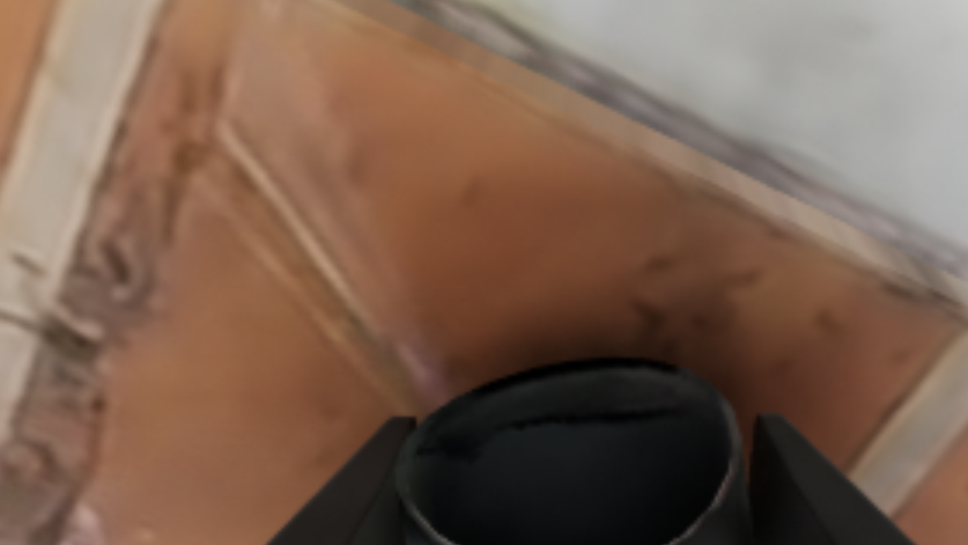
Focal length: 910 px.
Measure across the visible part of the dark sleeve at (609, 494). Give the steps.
Physical size ≈ 3.4 cm
Endpoints: (399, 509), (745, 485)
Apparent size = √((745 − 399)² + (509 − 485)²) = 347 px
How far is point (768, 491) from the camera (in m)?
0.10
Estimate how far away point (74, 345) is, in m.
0.11
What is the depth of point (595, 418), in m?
0.10
